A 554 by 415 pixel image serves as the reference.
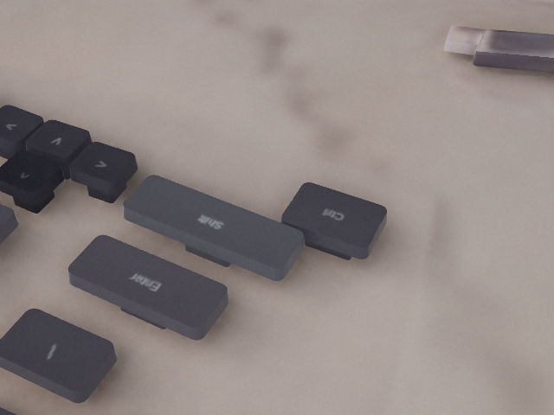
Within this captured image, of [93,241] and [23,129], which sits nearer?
[93,241]

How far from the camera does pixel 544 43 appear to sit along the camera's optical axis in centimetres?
28.8

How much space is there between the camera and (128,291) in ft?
0.683

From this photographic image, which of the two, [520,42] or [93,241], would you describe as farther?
[520,42]

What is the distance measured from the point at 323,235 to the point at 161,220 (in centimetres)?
4.3

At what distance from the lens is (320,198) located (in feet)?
0.760

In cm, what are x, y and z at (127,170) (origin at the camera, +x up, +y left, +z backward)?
(1.0, 4.2, -24.1)

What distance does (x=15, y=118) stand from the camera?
0.256 meters

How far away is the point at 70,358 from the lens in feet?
0.637

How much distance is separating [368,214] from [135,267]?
63mm

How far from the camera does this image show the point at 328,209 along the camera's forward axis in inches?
9.00

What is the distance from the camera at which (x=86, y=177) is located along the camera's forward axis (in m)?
0.239

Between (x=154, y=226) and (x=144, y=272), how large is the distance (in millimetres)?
18

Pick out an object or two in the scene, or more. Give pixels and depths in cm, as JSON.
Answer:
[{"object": "enter keycap", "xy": [139, 280], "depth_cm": 21.1}, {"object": "backslash keycap", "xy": [86, 364], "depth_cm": 19.3}]

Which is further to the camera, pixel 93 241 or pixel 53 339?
pixel 93 241

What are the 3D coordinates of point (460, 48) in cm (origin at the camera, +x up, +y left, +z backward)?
(5.5, -6.4, -29.5)

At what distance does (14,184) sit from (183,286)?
0.061m

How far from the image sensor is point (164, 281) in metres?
0.211
